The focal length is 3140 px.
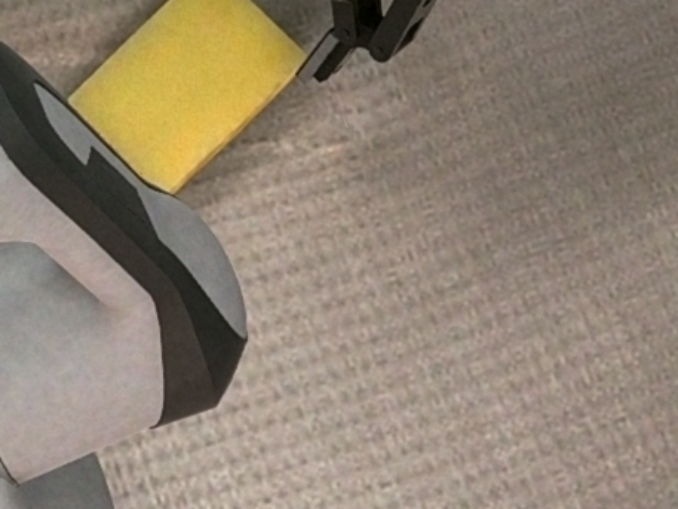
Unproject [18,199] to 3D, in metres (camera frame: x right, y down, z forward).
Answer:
(-0.113, -0.019, 1.110)

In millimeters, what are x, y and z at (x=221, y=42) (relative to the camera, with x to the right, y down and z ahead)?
(-58, -105, 1554)

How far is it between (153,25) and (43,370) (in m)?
0.356

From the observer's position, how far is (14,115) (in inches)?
43.13

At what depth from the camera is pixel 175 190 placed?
5.117ft

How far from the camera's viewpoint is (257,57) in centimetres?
155.3

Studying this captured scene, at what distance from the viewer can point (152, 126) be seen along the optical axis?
1546mm

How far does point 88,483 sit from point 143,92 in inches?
11.33

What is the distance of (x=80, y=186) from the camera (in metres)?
1.131

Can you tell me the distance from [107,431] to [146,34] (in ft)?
1.128

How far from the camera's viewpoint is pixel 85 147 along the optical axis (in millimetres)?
1154

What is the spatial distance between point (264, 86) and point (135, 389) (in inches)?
13.23

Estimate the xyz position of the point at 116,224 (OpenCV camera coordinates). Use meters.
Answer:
(-0.082, -0.011, 1.161)

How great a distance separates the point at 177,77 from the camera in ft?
5.086

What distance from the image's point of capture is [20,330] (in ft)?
4.054

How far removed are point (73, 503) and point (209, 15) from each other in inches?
13.34

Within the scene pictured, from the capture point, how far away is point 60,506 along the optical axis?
51.12 inches

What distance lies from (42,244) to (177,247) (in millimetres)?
90
